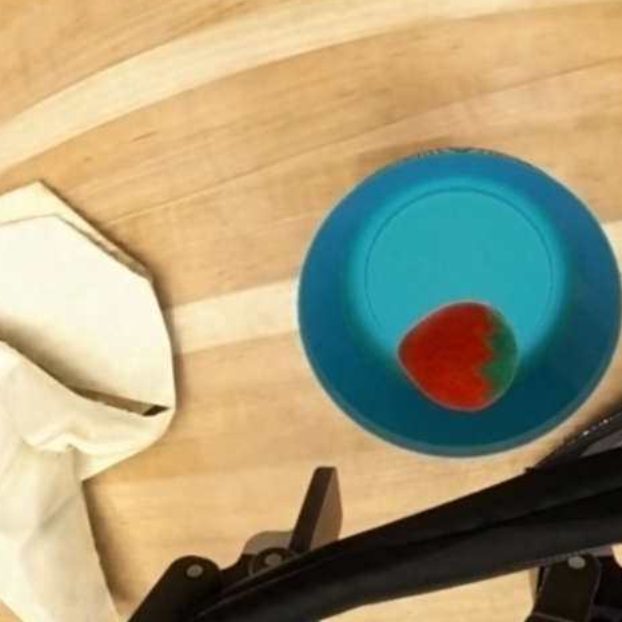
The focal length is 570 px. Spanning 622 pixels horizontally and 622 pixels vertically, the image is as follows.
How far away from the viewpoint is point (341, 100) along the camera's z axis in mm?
248

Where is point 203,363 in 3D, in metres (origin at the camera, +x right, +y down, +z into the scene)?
(-0.060, 0.028, 0.312)

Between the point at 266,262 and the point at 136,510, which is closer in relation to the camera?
the point at 266,262

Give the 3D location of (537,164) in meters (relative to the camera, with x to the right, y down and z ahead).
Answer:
(0.099, -0.069, 0.237)

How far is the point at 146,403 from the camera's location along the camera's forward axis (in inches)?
12.82

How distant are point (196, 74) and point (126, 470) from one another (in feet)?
0.803

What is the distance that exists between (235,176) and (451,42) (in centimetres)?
11.8

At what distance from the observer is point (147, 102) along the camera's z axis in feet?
0.881

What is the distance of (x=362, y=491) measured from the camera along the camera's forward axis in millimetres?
320

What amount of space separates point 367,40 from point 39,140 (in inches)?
7.30

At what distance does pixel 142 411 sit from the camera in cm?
32.9

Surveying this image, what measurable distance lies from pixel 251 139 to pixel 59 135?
114 mm

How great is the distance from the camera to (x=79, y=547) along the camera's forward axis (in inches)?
13.96

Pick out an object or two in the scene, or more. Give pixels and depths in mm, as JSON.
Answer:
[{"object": "red toy strawberry", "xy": [450, 353], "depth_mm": 204}]

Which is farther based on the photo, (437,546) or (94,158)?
(94,158)

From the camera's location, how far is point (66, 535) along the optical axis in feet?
1.136

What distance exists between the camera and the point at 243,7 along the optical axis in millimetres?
243
